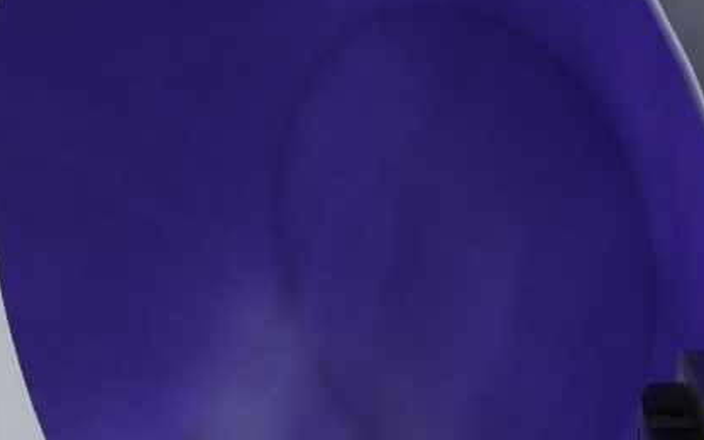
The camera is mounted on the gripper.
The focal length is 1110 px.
(1) Report the depth value at the spot at (88,415).
Solution: 28 cm
(2) How far away does the spot at (232,288) sit from the point where this was shot?
Solution: 28 cm
(3) Tell me how far into the scene the spot at (682,293) sits, measured from the camera.
Solution: 18 cm
(4) What's the distance to the spot at (212,134) from the camera position?
Solution: 27 cm
(5) In this image, is the spot at (66,427) over 10 cm away from the camera? Yes or no?
Solution: Yes
